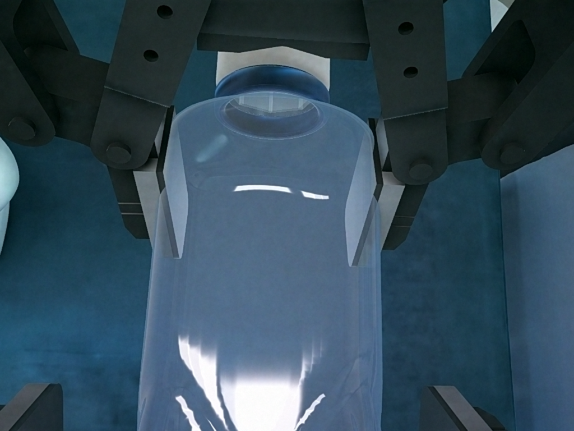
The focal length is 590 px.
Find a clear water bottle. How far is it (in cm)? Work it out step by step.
Location: (276, 271)
Endpoints: (152, 248), (380, 248)
Span in pixels = 380 - 152 = 228 px
Actual span ≈ 5.1 cm
Depth = focal length × actual span / span in pixels = 590 × 5.1 / 228 = 13.2 cm
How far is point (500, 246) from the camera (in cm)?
37.7
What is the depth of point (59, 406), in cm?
13.5
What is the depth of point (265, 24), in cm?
10.1
